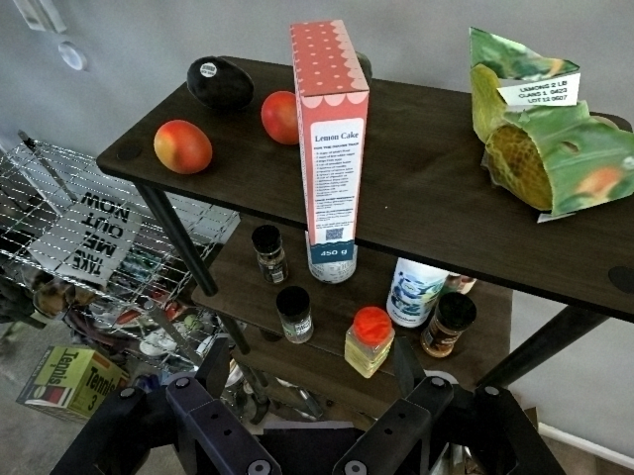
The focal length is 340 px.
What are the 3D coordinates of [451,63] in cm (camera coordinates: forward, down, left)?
(56.4, -28.5, -22.0)

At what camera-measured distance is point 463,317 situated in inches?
19.72

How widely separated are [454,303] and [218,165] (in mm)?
386

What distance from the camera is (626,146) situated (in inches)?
12.56

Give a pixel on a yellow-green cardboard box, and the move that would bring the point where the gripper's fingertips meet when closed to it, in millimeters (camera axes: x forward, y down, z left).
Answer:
(49, 392), offset (1123, 534, 1022)

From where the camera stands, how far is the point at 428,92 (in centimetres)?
48.3

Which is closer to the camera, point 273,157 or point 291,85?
point 273,157

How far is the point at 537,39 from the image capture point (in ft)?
1.631

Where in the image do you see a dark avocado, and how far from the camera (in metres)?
(219, 73), 0.424 metres

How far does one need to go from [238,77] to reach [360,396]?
0.797 metres

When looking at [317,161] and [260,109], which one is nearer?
[317,161]

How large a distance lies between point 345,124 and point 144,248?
5.569ft

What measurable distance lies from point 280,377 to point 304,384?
6.7 cm

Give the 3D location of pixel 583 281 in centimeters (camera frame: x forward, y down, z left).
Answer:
(29.3, 3.8, -22.7)

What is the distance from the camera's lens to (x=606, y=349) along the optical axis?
0.933 metres

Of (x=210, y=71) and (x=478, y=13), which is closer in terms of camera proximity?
(x=210, y=71)

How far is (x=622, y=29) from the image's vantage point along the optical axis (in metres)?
0.455

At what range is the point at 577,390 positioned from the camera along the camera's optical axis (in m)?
1.135

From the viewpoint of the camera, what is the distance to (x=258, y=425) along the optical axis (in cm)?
150.2
